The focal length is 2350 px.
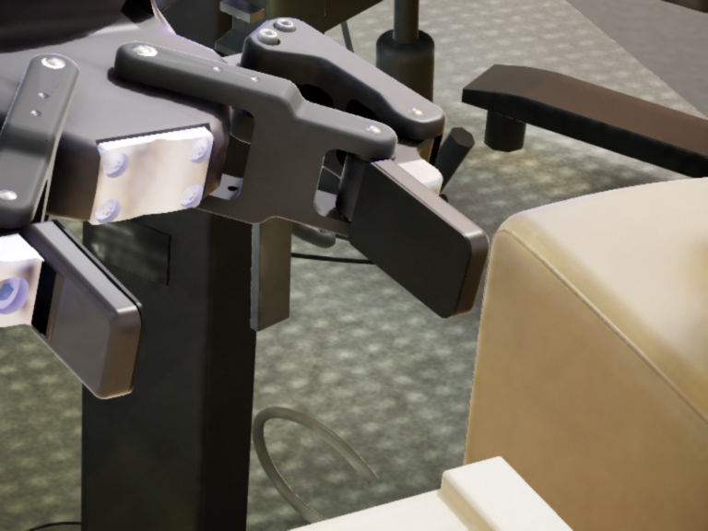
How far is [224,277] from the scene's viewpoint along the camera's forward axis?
1.183 m

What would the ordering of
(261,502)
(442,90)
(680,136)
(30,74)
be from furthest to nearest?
(442,90), (680,136), (261,502), (30,74)

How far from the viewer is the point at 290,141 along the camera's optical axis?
548 mm

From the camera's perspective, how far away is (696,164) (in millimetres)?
2170

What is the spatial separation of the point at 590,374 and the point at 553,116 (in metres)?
1.496

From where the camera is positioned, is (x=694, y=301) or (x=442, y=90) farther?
(x=442, y=90)

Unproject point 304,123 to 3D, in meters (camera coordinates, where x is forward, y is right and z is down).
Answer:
(0.546, -0.011, -0.033)

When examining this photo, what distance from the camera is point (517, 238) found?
0.782 metres

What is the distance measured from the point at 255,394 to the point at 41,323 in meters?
1.424

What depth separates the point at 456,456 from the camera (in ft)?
6.104

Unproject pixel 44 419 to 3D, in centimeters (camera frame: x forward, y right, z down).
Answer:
(186.6, -24.6, 12.3)

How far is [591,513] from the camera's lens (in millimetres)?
762

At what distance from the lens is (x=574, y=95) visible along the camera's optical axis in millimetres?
2249

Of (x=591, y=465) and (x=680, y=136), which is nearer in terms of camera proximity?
(x=591, y=465)

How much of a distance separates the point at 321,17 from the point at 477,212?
1.237 metres

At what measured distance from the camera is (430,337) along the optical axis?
2.005 metres

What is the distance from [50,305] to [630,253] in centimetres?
31.6

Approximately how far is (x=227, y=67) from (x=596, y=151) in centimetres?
178.1

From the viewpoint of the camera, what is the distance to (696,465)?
69.9cm

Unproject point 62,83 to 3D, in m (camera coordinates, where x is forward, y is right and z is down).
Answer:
(0.528, -0.066, -0.041)

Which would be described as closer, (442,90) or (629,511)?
(629,511)

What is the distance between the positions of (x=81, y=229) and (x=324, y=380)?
12.32 inches

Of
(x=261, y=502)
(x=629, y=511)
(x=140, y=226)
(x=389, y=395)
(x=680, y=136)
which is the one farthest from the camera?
(x=680, y=136)
